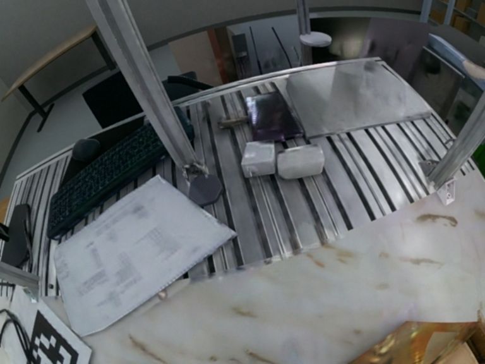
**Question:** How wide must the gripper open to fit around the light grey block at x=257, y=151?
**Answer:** 49 millimeters

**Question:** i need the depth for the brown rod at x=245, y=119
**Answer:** 420 millimeters

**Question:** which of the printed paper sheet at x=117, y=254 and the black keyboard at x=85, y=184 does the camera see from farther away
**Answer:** the black keyboard

